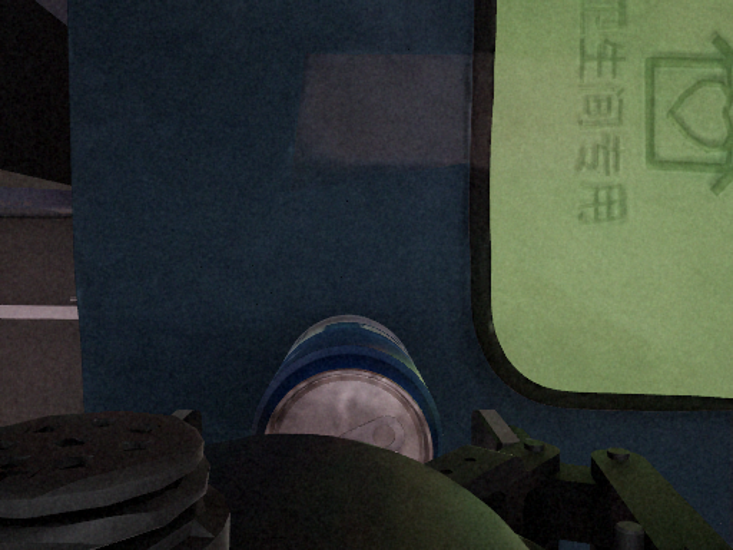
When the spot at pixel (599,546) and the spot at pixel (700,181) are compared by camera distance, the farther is the spot at pixel (700,181).
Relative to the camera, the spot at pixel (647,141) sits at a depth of 0.300 meters.
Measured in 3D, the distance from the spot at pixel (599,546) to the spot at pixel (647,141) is 0.219 meters.
